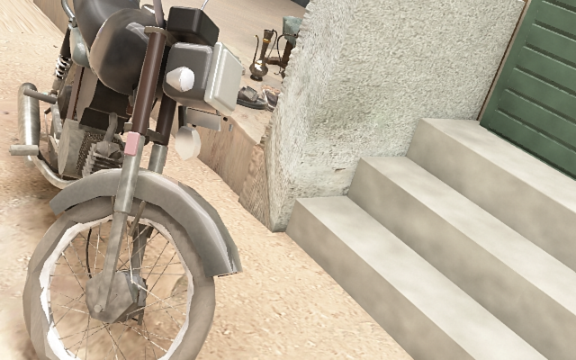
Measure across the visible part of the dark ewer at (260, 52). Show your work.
True size ≈ 28.9 cm
Endpoints: (253, 80), (267, 29)
Apparent size = sqrt((267 - 253)^2 + (80 - 29)^2) = 53 px
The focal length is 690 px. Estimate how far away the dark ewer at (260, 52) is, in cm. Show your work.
Distance from the camera = focal length * true size / apparent size = 690 * 28.9 / 53 = 376.2 cm
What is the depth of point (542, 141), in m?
2.913
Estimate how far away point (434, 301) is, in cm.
237.3
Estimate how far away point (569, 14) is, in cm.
280.3
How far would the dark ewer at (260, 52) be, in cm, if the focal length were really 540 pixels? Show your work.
Distance from the camera = focal length * true size / apparent size = 540 * 28.9 / 53 = 294.5 cm
